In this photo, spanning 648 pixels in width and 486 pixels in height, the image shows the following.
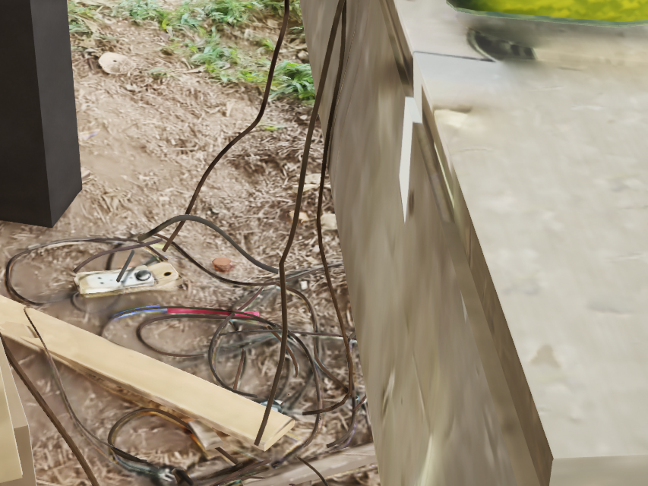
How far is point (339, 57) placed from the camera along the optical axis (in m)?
1.92

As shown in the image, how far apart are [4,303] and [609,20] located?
121.2cm

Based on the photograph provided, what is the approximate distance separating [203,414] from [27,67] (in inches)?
26.48

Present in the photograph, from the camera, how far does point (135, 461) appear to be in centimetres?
204.7

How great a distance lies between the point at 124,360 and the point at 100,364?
0.120 feet

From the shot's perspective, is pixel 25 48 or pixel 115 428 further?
pixel 25 48

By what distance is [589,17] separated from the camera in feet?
5.05

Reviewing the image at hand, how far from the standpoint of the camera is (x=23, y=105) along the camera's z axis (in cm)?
242.9

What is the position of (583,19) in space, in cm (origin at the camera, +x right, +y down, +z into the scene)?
(27.3, -23.6, 154.3)

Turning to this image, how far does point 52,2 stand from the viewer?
2407mm

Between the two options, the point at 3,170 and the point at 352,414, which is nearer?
the point at 352,414

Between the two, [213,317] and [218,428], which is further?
[213,317]

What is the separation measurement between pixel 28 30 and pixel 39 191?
11.91 inches

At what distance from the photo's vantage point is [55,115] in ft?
8.17

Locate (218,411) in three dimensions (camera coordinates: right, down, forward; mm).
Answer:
(-154, 245, 2133)

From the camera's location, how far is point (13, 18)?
2346 mm

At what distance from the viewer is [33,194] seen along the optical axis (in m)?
2.52
